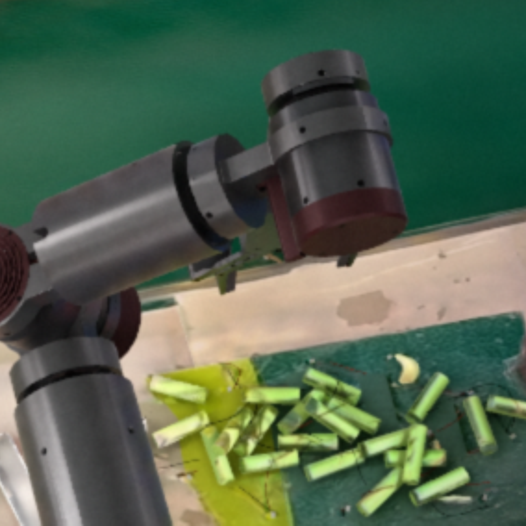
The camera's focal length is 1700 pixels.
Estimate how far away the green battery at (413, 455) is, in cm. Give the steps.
Physical span ≈ 5.5 cm
Edges: (409, 485), (419, 424)
Span in pixels = √((419 - 409)² + (485 - 424)²) = 62 px
Distance = focal length · physical span / span in pixels = 1700 · 5.5 / 62 = 150.8 cm
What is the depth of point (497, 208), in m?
1.63
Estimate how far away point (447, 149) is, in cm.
166.6
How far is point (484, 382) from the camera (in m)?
1.53
